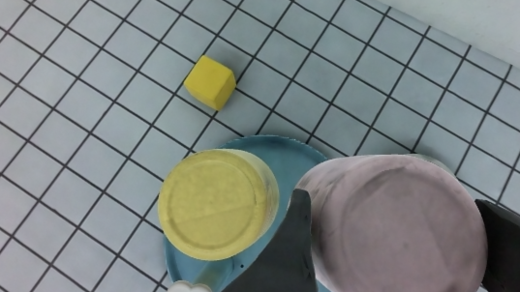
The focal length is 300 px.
the yellow cup at (218,222) width, estimated: 5.6cm
the yellow cup at (218,222) range from camera: 15.3cm
the yellow block at (204,88) - width: 4.5cm
est. distance the yellow cup at (218,222) to the yellow block at (204,88): 15.4cm
